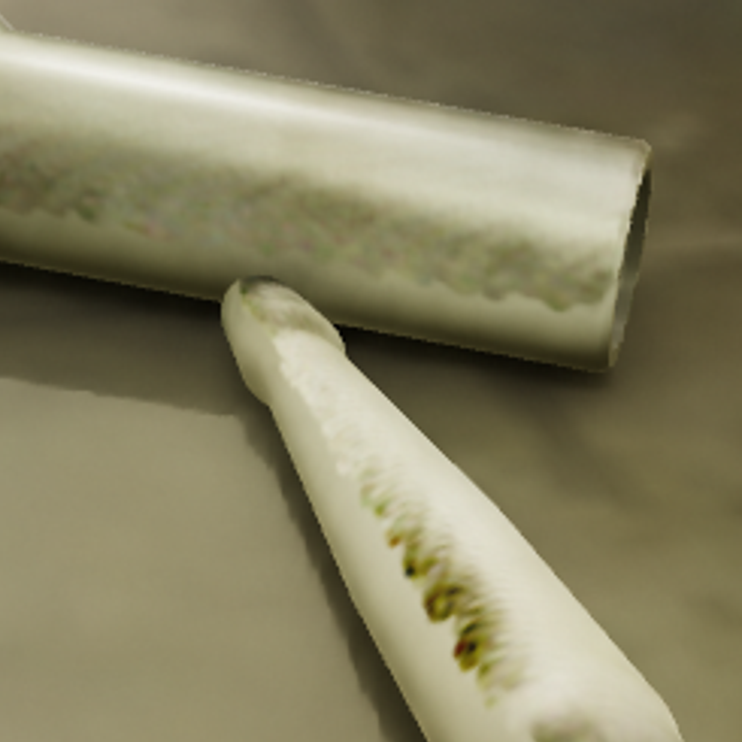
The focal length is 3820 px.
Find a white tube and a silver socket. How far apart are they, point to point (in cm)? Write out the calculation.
White tube: pixel (586, 740), depth ~ 29.2 cm
Silver socket: pixel (289, 162), depth ~ 36.7 cm
Difference across the image ~ 5.5 cm
Depth difference = 36.7 - 29.2 = 7.5 cm
Straight-line distance = sqrt(difference across the image**2 + depth difference**2) = sqrt(5.5**2 + 7.5**2) = 9.3 cm
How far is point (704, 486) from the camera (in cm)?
35.9
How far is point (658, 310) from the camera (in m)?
0.388
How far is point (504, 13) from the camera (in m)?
0.450
